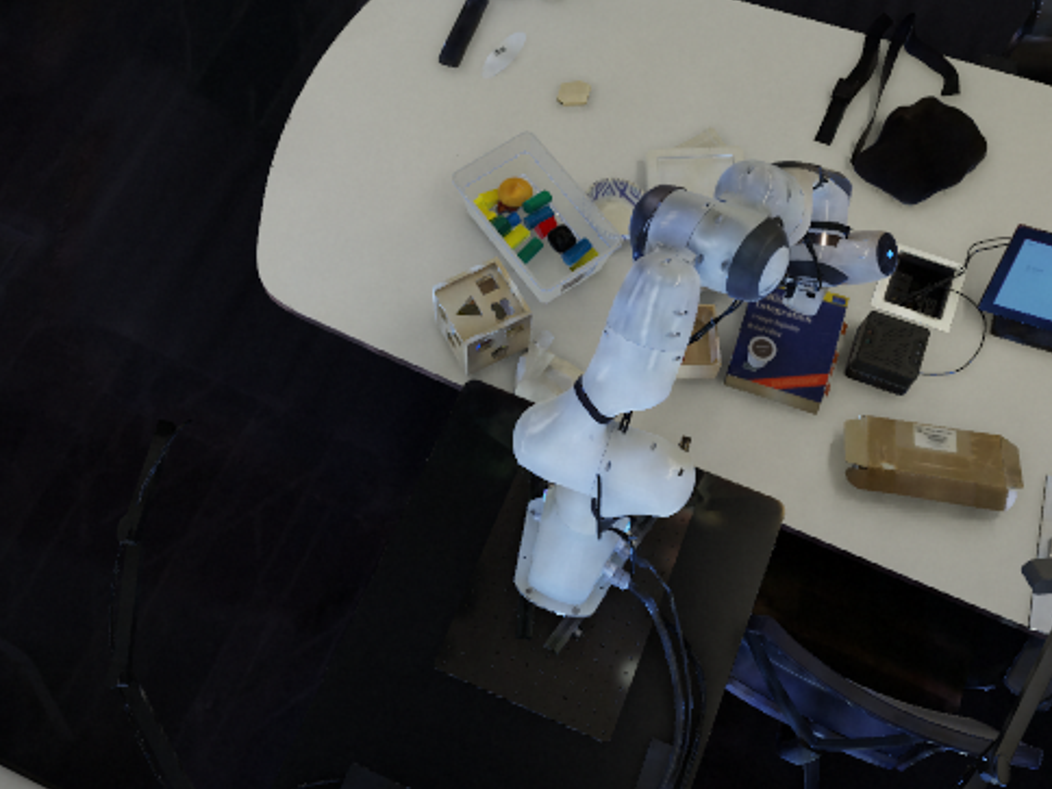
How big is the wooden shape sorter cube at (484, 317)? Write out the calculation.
Real size ≈ 19.6 cm
Endpoints: (461, 271), (504, 358)
Apparent size = √((504 - 461)² + (358 - 271)²) = 97 px
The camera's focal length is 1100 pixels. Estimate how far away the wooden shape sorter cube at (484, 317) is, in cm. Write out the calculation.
Distance = focal length × real size / apparent size = 1100 × 19.6 / 97 = 222.3 cm
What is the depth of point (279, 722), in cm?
265.2
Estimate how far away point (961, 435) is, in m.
2.040
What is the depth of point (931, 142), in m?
2.289
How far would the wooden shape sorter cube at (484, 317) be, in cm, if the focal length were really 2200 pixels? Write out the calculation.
Distance = focal length × real size / apparent size = 2200 × 19.6 / 97 = 444.5 cm
